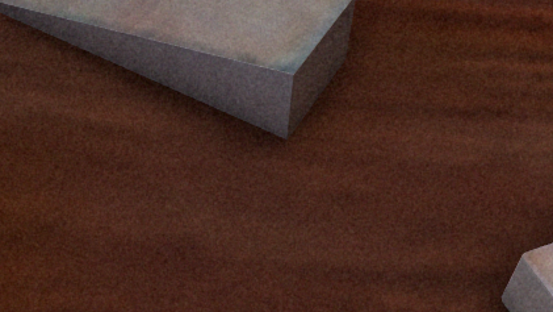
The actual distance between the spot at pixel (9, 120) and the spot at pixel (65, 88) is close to 1.5 centimeters.
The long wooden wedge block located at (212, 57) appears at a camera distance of 16.6 centimeters.
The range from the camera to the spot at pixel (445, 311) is 14.9 centimeters.
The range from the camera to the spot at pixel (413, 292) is 15.1 centimeters.
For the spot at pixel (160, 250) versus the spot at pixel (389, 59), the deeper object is the spot at pixel (389, 59).
